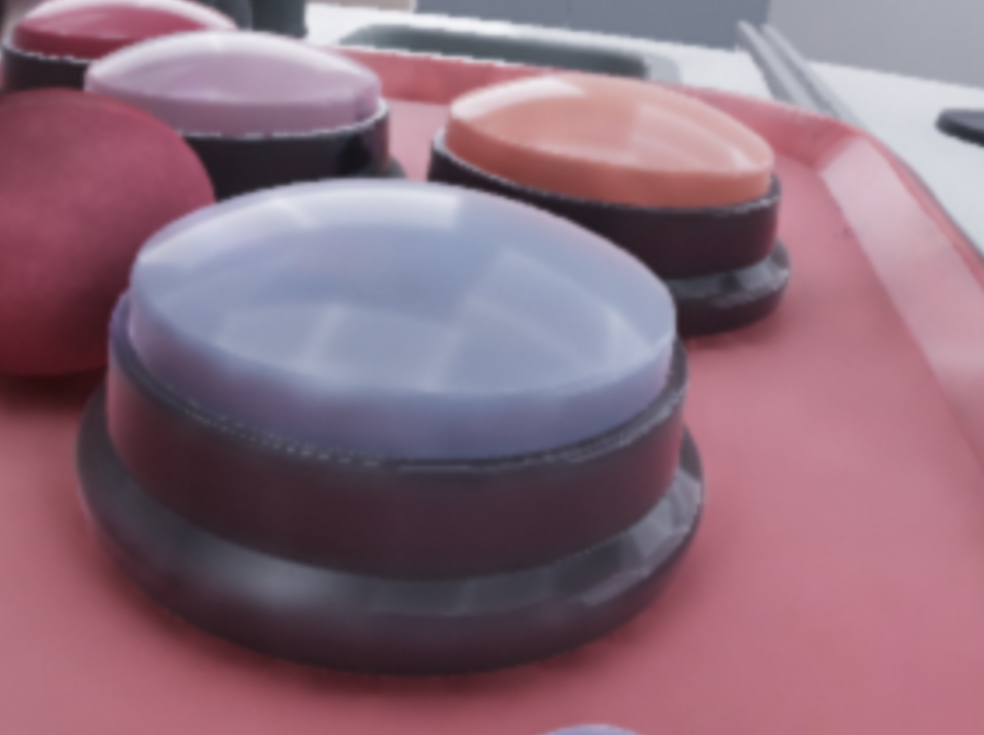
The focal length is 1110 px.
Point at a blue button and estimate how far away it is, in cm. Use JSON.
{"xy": [344, 474], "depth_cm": 11.3}
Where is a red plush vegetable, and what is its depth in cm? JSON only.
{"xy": [40, 229], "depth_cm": 15.6}
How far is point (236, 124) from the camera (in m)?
0.23
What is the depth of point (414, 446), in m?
0.12
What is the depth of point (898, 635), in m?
0.13
